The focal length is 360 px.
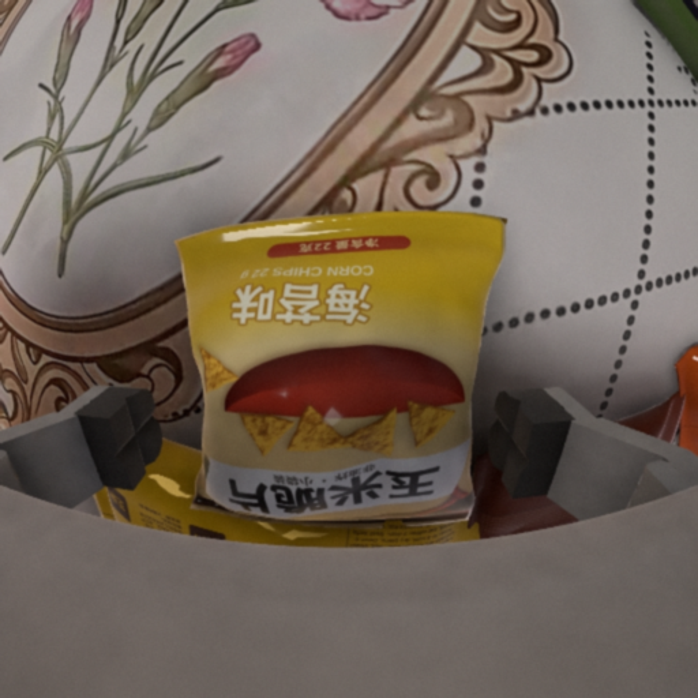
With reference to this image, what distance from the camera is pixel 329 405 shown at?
6.6 centimetres

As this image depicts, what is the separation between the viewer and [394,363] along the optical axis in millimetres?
68

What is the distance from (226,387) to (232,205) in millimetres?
53

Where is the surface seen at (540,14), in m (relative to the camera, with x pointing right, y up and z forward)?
(0.057, 0.099, 0.063)

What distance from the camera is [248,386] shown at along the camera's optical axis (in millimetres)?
69

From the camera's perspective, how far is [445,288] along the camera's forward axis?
0.08m

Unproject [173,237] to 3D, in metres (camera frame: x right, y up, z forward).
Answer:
(-0.051, 0.032, 0.094)

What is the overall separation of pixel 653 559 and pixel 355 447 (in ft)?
0.18

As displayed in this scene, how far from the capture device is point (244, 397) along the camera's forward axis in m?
0.07

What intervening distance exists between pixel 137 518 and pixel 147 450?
59 mm

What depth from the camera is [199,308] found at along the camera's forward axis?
7.5cm

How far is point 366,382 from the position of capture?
0.07 meters

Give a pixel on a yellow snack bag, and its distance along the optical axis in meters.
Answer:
(296, 387), 0.068 meters

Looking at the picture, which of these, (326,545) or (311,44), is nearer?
(311,44)

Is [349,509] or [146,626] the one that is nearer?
[146,626]

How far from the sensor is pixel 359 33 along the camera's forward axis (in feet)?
0.24
